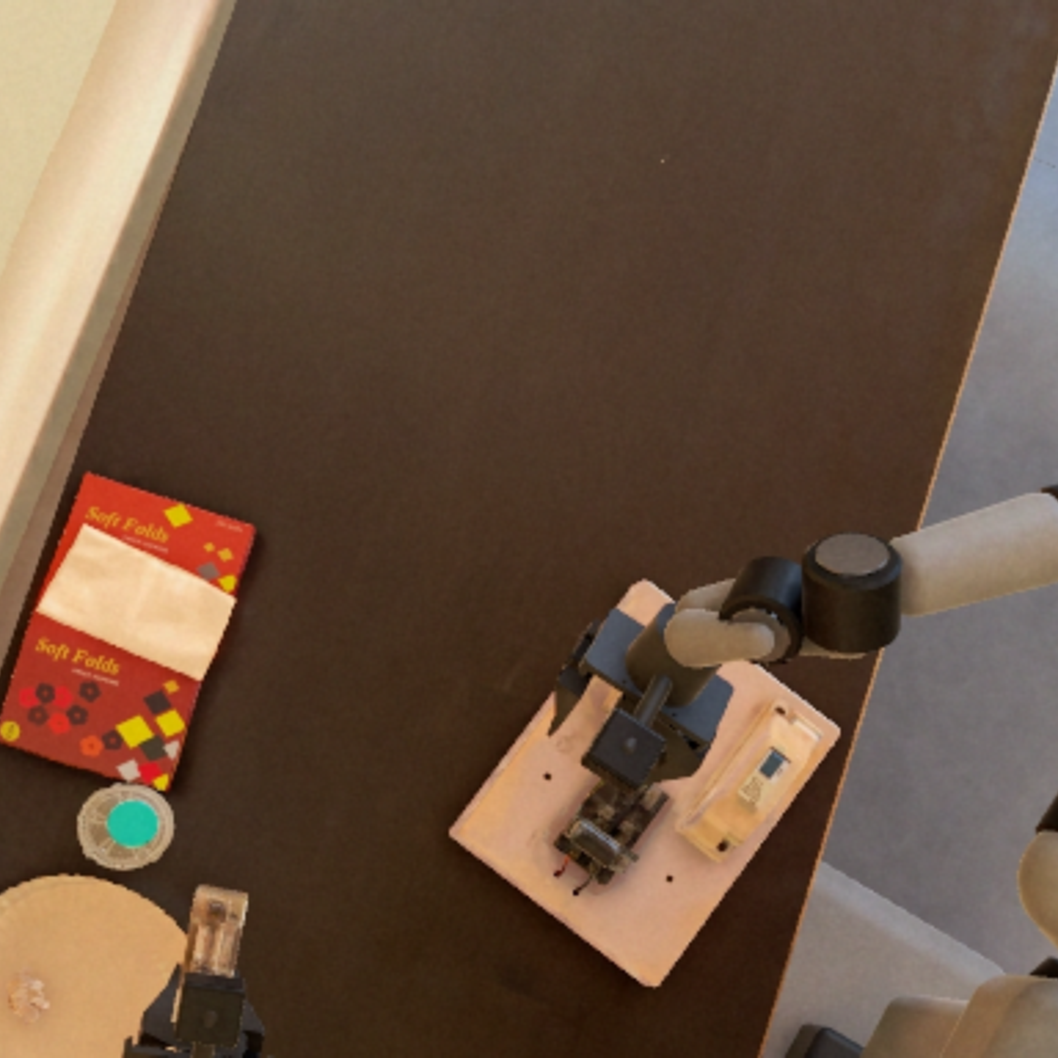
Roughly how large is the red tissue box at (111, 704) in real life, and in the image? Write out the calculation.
Physical size ≈ 13.5 cm
Opposite edges: (14, 672), (186, 729)
Size in the image = sqrt((186 - 14)^2 + (729 - 672)^2) = 181 px
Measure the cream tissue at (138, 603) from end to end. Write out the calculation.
Physical size ≈ 13.0 cm
Opposite edges: (61, 567), (219, 641)
Size in the image = sqrt((219 - 61)^2 + (641 - 567)^2) = 174 px
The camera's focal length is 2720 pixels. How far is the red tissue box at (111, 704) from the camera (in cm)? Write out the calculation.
Depth = focal length * physical size / size in the image = 2720 * 13.5 / 181 = 202.9 cm
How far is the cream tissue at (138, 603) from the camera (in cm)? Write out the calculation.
Depth = focal length * physical size / size in the image = 2720 * 13.0 / 174 = 203.2 cm
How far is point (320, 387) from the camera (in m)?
2.091
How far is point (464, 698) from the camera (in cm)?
207.1
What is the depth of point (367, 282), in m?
2.105
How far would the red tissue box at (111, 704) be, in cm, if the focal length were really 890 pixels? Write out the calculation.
Depth = focal length * physical size / size in the image = 890 * 13.5 / 181 = 66.4 cm
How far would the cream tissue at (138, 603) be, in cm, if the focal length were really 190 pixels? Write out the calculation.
Depth = focal length * physical size / size in the image = 190 * 13.0 / 174 = 14.2 cm
